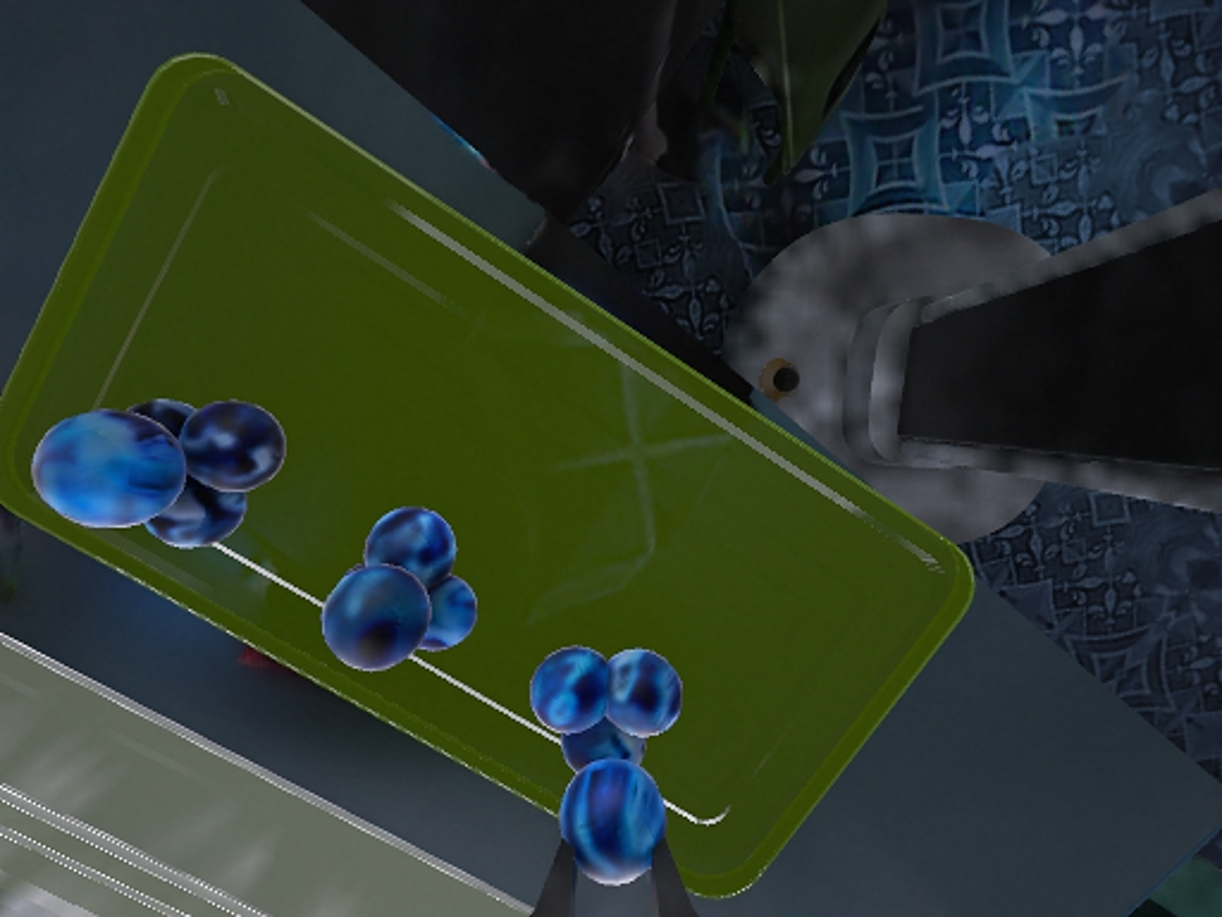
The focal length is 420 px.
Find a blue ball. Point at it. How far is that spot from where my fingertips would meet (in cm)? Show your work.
Where the fingertips would meet: pixel (613, 807), depth ≈ 11.5 cm
Blue ball: pixel (609, 851), depth ≈ 9.7 cm
Ahead = object depth − fingertip depth = 9.7 − 11.5 = -1.8 cm
Right of the fingertips ≈ -0.1 cm
Down from the fingertips ≈ -0.5 cm
Distance = √(ahead² + right² + down²) = √((-1.8)² + (-0.1)² + (-0.5)²) = 1.9 cm
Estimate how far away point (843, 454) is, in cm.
66.6
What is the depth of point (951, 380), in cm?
48.6
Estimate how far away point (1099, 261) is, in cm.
34.2
